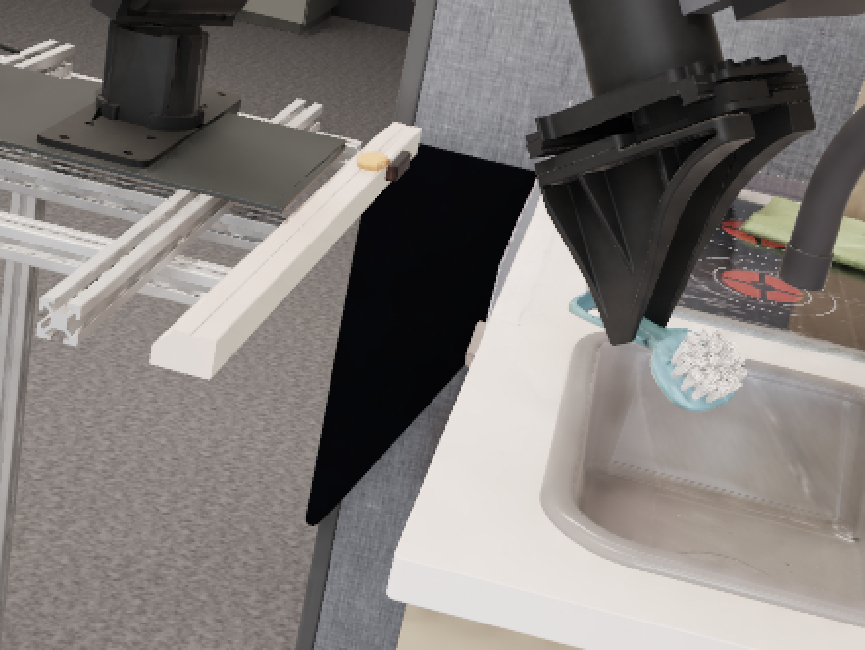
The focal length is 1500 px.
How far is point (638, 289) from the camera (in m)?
0.644
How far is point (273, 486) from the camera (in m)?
1.897
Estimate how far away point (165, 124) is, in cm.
94.4
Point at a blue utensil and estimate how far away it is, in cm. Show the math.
Location: (687, 352)
Endpoints: (651, 361), (745, 377)
Span in the image = √((745 − 651)² + (377 − 361)²) = 95 px
Real span ≈ 4.0 cm
Depth = focal length × real span ÷ span in the image = 1500 × 4.0 ÷ 95 = 63.2 cm
